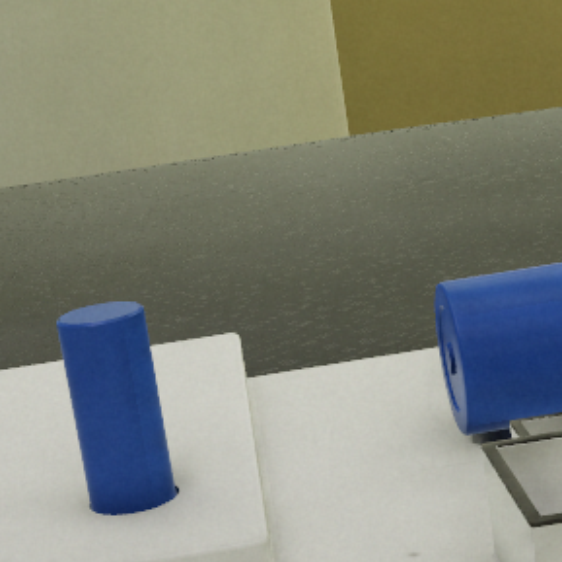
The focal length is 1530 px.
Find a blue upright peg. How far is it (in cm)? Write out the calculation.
Pixel: (123, 454)
Edge pixels: (97, 303), (136, 513)
Apparent size = sqrt((136 - 97)**2 + (513 - 303)**2) = 214 px
Real size ~ 3.9 cm
Distance from the camera = focal length * real size / apparent size = 1530 * 3.9 / 214 = 27.9 cm
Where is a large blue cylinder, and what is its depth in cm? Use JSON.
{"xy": [510, 368], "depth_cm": 31.4}
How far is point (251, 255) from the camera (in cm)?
60.5
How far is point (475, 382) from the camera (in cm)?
31.5
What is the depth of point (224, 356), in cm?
37.6
